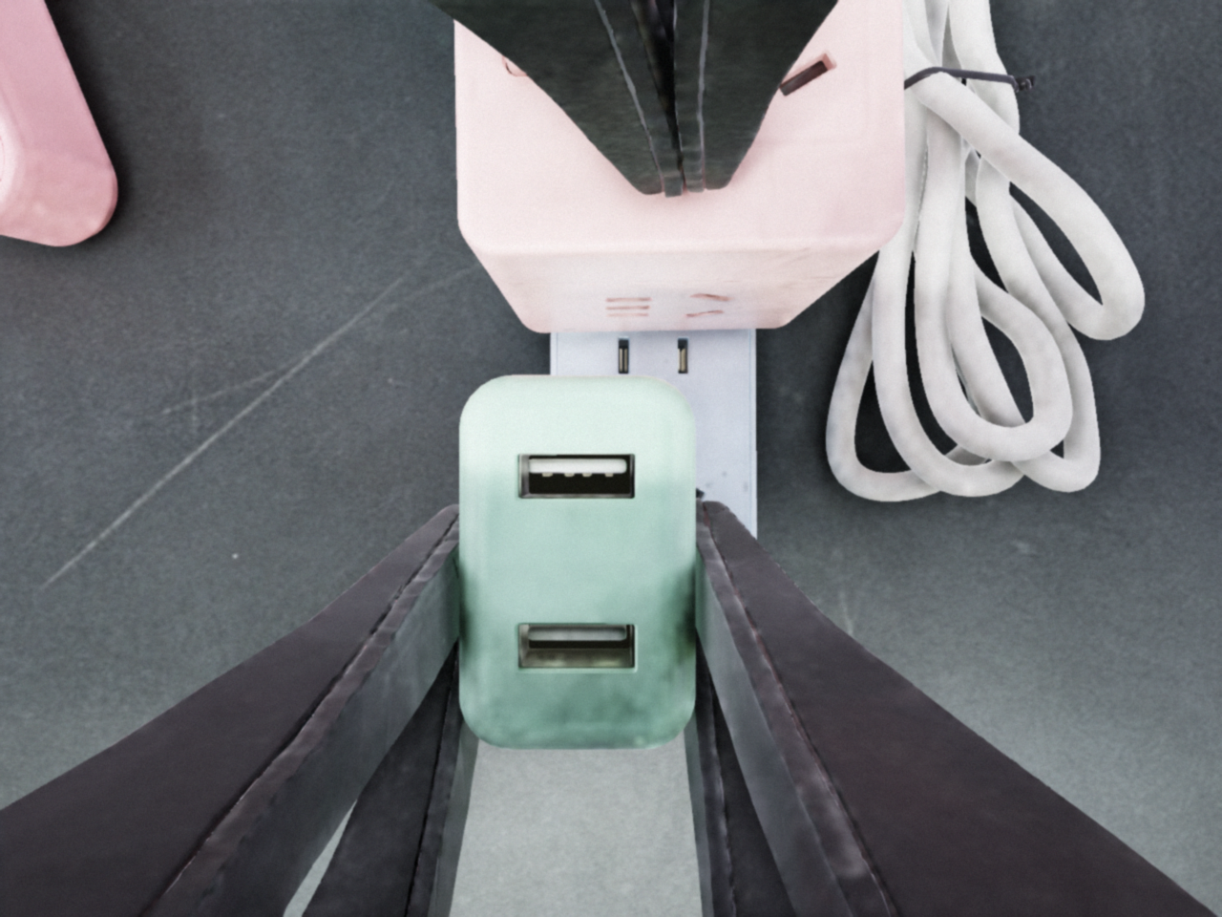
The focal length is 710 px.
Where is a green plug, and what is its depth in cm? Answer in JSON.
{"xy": [568, 648], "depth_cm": 8.4}
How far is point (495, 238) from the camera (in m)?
0.09
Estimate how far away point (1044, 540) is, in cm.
17.8
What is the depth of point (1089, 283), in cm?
17.9
